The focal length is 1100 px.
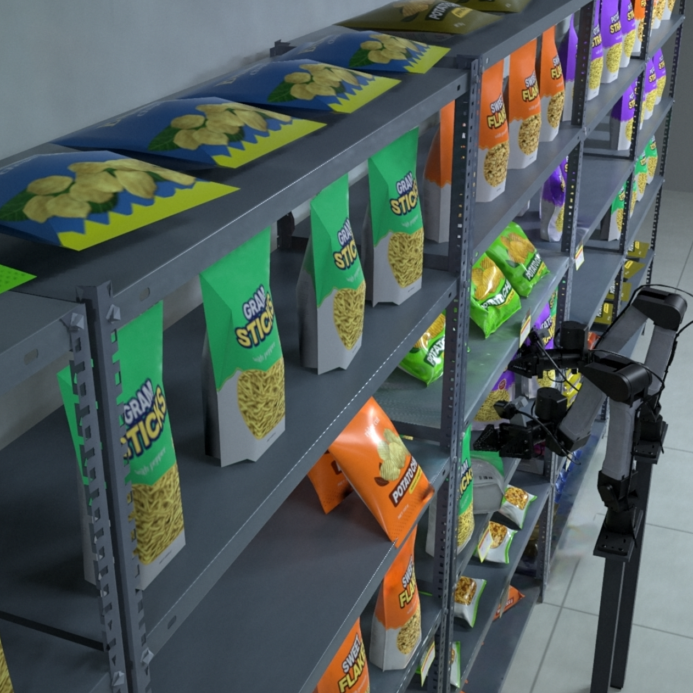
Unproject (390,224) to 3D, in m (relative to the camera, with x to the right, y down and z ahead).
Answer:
(0.073, -0.206, 1.844)

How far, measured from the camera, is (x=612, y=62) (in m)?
3.578

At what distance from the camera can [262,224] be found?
1215 millimetres

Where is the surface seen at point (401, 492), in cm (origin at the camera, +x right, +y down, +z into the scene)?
(9.7, 26.0, 194.4)

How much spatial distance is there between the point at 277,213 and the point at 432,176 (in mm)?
914

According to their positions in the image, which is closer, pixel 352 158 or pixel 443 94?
pixel 352 158

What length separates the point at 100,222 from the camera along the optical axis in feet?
3.294

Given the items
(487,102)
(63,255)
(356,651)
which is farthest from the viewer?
(487,102)

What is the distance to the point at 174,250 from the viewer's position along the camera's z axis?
1.065m

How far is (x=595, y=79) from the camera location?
335.2 centimetres

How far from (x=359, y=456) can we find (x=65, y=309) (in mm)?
1056

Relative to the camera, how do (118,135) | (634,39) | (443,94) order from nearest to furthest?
1. (118,135)
2. (443,94)
3. (634,39)

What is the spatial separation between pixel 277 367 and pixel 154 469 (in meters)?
0.308

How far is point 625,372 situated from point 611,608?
2.024 feet

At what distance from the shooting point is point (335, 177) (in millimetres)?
1393

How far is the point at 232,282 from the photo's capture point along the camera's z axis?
4.430ft

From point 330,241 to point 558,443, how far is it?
1.150 meters

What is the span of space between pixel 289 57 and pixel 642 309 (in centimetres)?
135.9

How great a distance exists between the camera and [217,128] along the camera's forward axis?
1.260 meters

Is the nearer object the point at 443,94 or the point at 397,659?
the point at 443,94

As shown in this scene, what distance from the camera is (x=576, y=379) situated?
395.8cm

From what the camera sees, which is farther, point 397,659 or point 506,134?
point 506,134

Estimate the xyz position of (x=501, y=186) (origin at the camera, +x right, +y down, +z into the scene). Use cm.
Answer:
(34.2, -35.3, 242.6)
